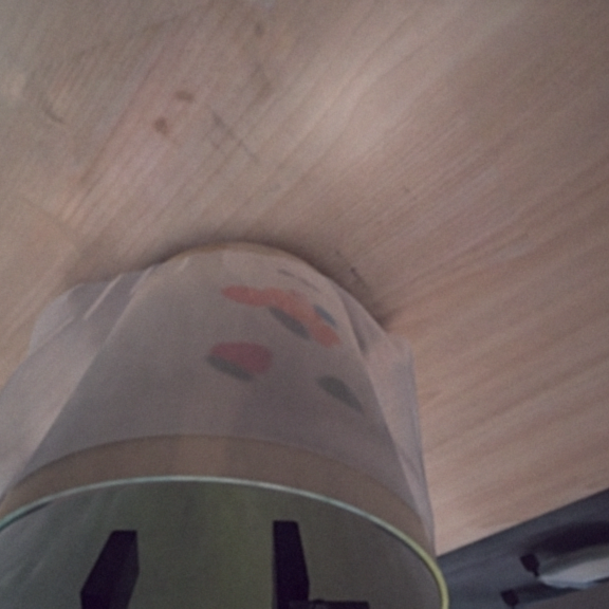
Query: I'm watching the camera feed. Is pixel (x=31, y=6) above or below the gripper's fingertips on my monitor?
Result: above
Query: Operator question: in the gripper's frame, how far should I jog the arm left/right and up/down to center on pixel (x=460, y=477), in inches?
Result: 6.7 right / 3.7 down
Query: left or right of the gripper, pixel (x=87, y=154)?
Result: left
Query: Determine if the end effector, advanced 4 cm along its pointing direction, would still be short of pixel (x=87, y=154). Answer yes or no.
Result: yes
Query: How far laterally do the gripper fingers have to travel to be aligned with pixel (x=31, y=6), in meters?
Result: 0.068 left
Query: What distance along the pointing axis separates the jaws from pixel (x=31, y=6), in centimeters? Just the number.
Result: 6.6
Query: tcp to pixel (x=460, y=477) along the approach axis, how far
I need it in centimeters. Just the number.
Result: 15.8
